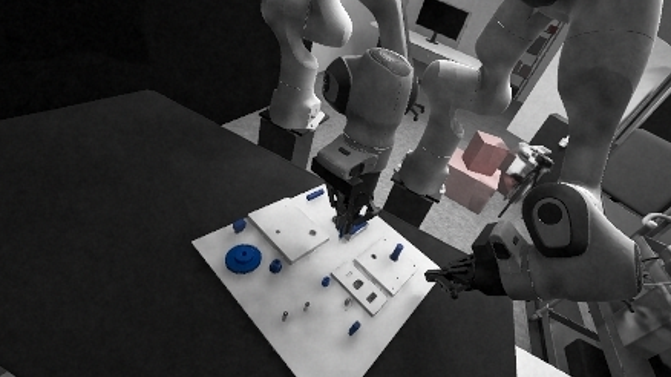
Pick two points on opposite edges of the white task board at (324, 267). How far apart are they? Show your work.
Physical span ≈ 37.9 cm
Edges: (274, 203), (385, 346)
Span in pixels = √((385 - 274)² + (346 - 203)²) = 181 px
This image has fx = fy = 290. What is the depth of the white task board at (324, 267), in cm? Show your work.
Distance from the camera = focal length · physical span / span in pixels = 290 · 37.9 / 181 = 60.7 cm
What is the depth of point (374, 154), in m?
0.460
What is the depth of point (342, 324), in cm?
51.9
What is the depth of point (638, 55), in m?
0.386
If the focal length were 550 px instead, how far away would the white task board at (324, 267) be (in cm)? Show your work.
Distance from the camera = focal length · physical span / span in pixels = 550 · 37.9 / 181 = 115.2 cm
